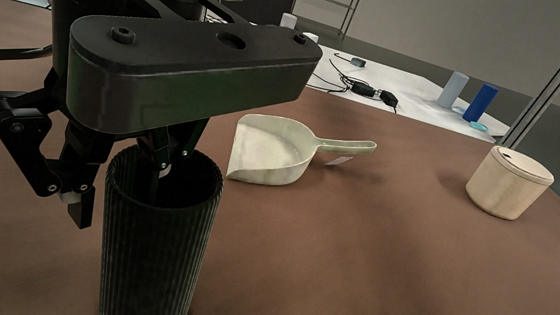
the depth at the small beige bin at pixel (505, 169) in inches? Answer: approx. 30.7 inches
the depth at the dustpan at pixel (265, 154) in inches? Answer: approx. 28.9 inches
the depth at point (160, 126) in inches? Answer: approx. 5.2 inches
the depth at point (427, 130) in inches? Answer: approx. 47.3 inches
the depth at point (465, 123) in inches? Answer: approx. 56.6 inches
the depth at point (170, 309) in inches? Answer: approx. 13.1 inches
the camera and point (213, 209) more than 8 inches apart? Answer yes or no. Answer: yes
